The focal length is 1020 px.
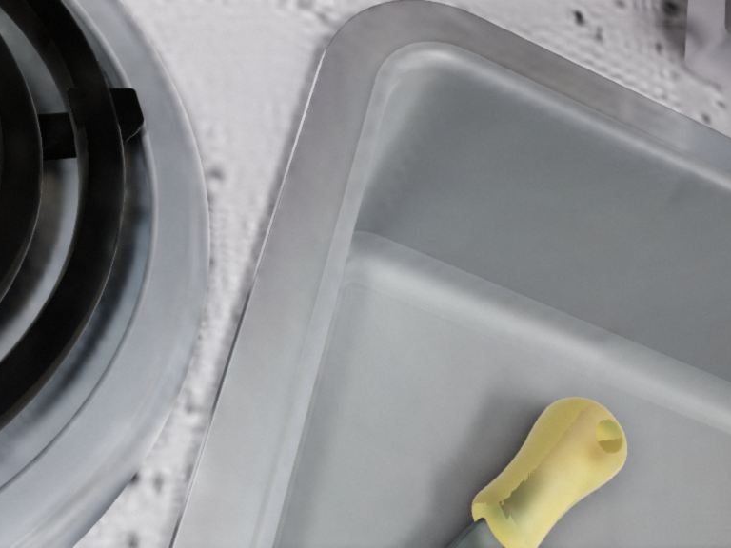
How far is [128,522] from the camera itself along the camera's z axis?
0.143 metres

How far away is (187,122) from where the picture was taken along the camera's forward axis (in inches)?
6.43

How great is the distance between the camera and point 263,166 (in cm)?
17.8

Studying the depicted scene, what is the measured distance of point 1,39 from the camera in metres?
0.147

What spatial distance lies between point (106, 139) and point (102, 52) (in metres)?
0.023

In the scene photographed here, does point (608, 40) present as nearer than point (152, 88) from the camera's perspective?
No

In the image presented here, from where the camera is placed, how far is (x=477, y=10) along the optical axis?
21.6 cm

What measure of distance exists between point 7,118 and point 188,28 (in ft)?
0.170

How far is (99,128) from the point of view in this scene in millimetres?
147

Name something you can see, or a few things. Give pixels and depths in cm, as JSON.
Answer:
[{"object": "yellow handled knife", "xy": [567, 467], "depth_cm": 23.5}]

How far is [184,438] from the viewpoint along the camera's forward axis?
152mm

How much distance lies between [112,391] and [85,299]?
0.52 inches

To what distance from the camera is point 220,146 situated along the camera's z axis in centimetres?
17.6

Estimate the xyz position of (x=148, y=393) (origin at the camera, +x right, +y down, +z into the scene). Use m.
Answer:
(-0.030, 0.017, 0.140)

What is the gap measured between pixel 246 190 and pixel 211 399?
0.039m

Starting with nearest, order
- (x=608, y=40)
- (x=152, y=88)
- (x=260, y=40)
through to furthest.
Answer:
(x=152, y=88)
(x=260, y=40)
(x=608, y=40)

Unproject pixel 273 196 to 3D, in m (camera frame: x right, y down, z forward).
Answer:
(-0.016, -0.013, 0.176)

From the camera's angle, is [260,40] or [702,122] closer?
[260,40]
